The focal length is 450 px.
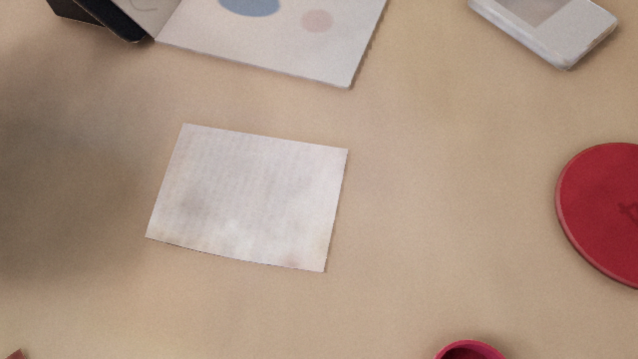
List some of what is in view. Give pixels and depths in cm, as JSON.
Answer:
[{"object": "white paper slip", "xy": [299, 184], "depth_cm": 27.4}]

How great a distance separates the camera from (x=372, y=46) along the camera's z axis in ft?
1.065

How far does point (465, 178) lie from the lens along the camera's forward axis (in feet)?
0.900

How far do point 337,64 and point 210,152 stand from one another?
0.350ft

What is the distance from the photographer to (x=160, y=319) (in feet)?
0.797

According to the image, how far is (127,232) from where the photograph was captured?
26.6 cm

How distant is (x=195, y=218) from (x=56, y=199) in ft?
0.298

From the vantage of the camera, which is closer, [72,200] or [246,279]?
[246,279]

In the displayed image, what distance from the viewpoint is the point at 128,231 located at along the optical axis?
10.50 inches

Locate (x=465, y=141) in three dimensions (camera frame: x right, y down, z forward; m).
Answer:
(0.093, -0.024, 0.286)

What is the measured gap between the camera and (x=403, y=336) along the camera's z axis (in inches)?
9.23

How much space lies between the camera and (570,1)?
32.3cm

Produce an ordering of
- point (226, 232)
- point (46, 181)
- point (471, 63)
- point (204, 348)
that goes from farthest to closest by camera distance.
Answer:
point (471, 63)
point (46, 181)
point (226, 232)
point (204, 348)

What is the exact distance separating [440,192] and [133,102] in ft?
0.702

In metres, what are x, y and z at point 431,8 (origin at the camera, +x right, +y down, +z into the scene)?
(0.085, -0.129, 0.339)

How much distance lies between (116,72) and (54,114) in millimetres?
50

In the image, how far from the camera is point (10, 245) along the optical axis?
26.5 cm

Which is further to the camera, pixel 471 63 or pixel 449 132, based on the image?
pixel 471 63
